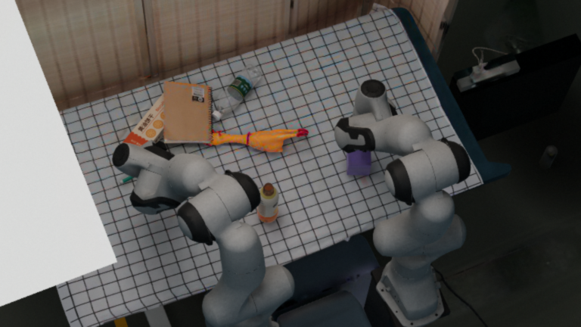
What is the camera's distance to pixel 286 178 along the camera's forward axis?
3.612m

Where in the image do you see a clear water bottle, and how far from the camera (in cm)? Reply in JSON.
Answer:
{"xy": [247, 85], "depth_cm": 369.8}

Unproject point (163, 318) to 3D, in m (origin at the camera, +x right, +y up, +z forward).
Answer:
(-0.458, -0.556, 4.124)

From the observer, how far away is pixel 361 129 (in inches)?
120.87

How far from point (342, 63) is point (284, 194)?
0.523 m

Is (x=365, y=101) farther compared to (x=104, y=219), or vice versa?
(x=104, y=219)

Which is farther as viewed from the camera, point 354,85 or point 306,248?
point 354,85

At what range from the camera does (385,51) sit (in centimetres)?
383.6

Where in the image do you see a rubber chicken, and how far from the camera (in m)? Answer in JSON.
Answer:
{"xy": [274, 141], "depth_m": 3.603}

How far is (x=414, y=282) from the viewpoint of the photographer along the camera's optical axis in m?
3.318

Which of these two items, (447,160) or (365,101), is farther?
(365,101)

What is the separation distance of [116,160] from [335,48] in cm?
99.3

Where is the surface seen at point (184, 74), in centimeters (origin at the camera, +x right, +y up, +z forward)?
(-35.0, 29.2, 377.2)

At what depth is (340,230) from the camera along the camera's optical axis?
11.604 feet

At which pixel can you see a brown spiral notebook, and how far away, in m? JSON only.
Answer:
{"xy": [194, 102], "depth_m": 3.667}

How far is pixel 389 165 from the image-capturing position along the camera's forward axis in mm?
2848

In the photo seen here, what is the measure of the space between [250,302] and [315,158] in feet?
2.531

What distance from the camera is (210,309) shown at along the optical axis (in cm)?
299.3

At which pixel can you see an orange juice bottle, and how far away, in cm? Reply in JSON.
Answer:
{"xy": [265, 203], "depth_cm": 340.5}

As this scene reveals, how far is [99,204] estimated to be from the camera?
355.1 centimetres

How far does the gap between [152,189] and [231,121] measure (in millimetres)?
630
